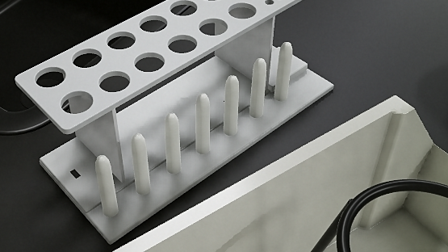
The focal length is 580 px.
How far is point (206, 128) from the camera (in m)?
0.444
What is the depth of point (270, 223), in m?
0.330
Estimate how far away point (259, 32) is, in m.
0.481
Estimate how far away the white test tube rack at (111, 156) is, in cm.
45.3
